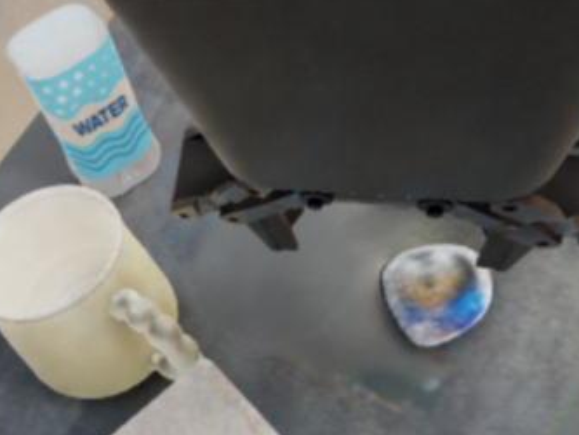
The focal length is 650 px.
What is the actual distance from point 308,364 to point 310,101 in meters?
0.22

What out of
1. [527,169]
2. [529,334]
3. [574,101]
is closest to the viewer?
[574,101]

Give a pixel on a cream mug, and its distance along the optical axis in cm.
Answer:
(105, 279), 27.8 cm

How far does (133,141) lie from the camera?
40.1cm

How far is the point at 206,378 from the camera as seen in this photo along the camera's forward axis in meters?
0.25

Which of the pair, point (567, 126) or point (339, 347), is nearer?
point (567, 126)

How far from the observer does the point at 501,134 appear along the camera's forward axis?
0.457 ft

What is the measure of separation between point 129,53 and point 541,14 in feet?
1.50

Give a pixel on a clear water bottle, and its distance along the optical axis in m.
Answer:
(51,14), 0.327 m

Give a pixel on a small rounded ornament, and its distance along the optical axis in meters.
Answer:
(428,275), 0.354 meters

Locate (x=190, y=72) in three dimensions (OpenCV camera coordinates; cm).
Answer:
(-2.0, -2.7, 12.7)

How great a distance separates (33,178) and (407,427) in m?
0.30

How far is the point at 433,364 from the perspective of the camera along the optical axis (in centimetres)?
32.4

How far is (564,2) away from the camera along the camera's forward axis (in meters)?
0.10

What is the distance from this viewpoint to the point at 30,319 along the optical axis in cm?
26.8

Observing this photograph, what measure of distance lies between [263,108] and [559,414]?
9.26 inches

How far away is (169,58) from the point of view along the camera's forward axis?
0.12 meters

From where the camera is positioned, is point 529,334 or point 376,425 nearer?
point 376,425

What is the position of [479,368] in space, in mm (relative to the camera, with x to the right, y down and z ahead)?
(90, 74, 320)

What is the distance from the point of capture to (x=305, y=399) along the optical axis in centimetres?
32.0
